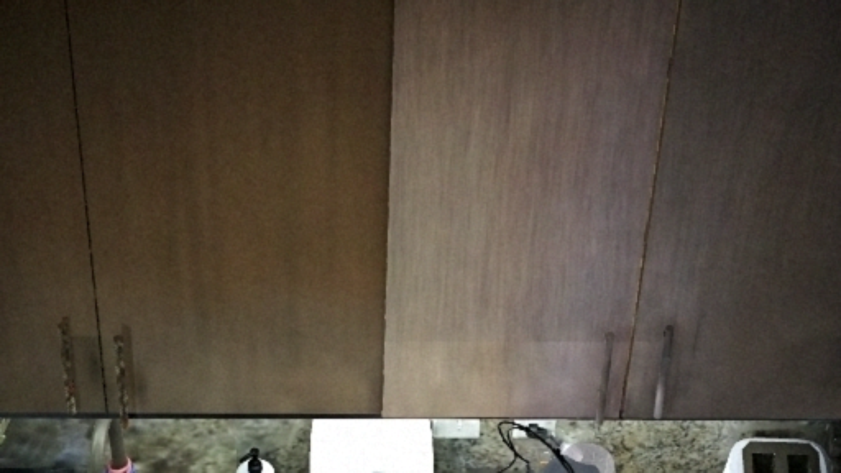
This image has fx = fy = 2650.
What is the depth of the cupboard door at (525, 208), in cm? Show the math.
Physical size ≈ 35.7 cm
Opposite edges: (389, 203), (647, 213)
Size in the image = sqrt((647 - 389)^2 + (213 - 203)^2) = 258 px
Distance from the camera = focal length * physical size / size in the image = 2650 * 35.7 / 258 = 366.7 cm
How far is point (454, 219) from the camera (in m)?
3.665
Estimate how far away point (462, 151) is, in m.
3.562
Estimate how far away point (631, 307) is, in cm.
381.8
